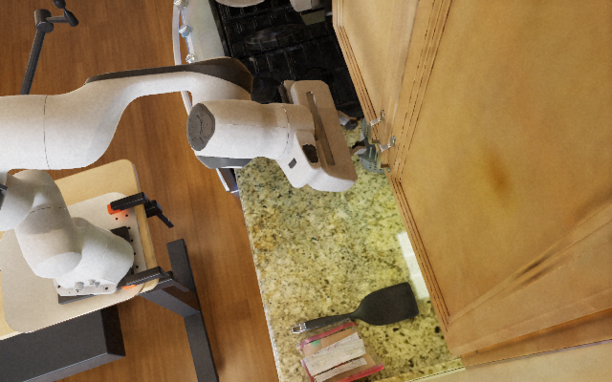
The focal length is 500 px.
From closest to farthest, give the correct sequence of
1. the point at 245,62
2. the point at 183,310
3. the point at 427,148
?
the point at 427,148, the point at 245,62, the point at 183,310

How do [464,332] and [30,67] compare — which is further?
[30,67]

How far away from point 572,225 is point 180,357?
2.10 meters

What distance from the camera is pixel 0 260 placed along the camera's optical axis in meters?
1.43

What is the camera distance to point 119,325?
6.975 ft

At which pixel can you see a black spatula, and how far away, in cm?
(387, 307), 133.7 cm

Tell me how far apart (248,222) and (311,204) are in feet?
0.63

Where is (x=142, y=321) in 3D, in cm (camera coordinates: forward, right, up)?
(227.4, -74.2, -59.0)

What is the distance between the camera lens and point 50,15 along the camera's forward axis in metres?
1.36

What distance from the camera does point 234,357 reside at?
7.186ft

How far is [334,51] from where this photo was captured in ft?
5.47

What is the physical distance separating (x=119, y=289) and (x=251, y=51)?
869 mm

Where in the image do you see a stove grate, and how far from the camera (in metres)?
[285,53], 1.622 metres

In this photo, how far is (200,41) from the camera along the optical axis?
1.69 m

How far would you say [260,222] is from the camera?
1.46 metres

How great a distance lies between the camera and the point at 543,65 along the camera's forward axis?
35.3 centimetres

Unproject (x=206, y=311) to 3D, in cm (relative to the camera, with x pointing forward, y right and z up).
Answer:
(227.3, -45.2, -54.7)

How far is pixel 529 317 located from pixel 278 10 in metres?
1.45

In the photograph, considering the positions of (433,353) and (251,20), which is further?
(251,20)

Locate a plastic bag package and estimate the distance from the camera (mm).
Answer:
(334, 356), 1234 mm
